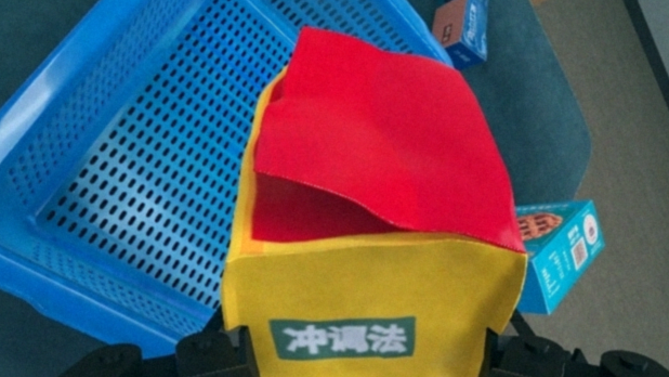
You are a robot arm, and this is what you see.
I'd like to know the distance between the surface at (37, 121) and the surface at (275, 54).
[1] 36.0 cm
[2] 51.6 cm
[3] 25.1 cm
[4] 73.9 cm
[3]
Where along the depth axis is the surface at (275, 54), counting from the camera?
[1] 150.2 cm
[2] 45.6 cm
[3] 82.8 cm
[2]
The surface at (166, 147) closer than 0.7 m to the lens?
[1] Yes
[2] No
[1]
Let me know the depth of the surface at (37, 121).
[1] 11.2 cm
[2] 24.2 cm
[2]
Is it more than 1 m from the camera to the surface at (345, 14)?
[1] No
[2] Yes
[1]
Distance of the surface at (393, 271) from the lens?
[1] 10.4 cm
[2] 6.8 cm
[1]
